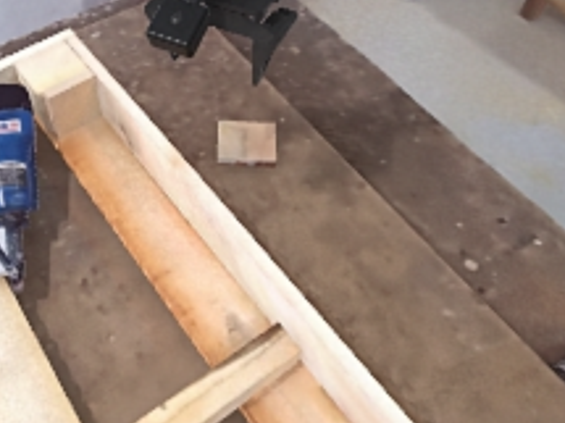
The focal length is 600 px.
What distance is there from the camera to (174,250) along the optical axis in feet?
2.442

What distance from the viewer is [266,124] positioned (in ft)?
2.944

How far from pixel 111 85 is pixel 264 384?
1.358 feet

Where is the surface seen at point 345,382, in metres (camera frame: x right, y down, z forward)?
(0.047, 0.155, 0.628)

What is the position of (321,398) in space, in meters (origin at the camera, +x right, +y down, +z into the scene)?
(0.027, 0.185, 0.680)

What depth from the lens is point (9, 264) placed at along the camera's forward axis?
0.682 metres

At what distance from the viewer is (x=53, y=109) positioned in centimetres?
76.4

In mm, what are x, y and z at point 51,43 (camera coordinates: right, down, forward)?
(-341, -245, 798)

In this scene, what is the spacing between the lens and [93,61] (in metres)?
0.787

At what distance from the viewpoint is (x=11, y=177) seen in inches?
27.62

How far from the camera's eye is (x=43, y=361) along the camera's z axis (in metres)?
0.655

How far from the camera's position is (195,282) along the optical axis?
72.7cm

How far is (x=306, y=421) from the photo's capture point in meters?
0.666
